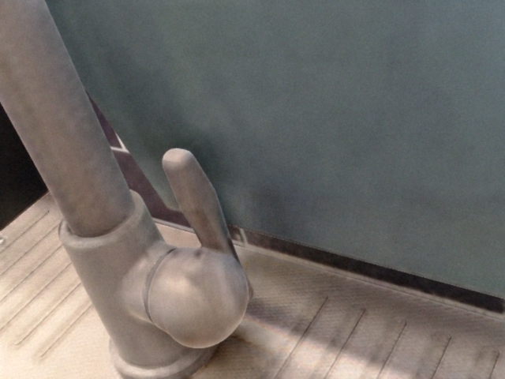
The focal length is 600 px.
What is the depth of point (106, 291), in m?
0.226
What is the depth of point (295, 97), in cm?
17.1
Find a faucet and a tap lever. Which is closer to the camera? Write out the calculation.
Faucet: at (26, 38), depth ≈ 17.3 cm
Tap lever: at (204, 280), depth ≈ 20.9 cm
Depths: 17.3 < 20.9
Closer: faucet
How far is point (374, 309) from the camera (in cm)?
25.3
